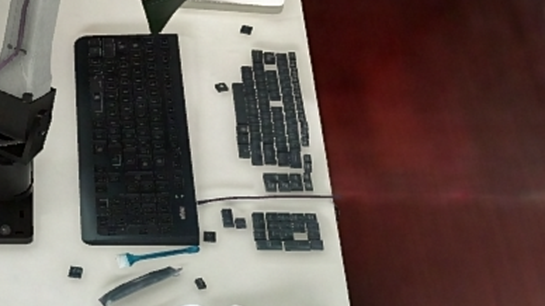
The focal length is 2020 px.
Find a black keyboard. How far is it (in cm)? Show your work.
Location: (128, 187)
Opposite edges: (77, 142), (189, 138)
Size in the image = √((189 - 77)² + (142 - 138)²) = 112 px
True size ≈ 14.7 cm
Distance from the camera = focal length × true size / size in the image = 2020 × 14.7 / 112 = 265.1 cm
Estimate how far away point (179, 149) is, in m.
2.642
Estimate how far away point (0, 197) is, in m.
2.521
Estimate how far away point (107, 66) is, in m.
2.787
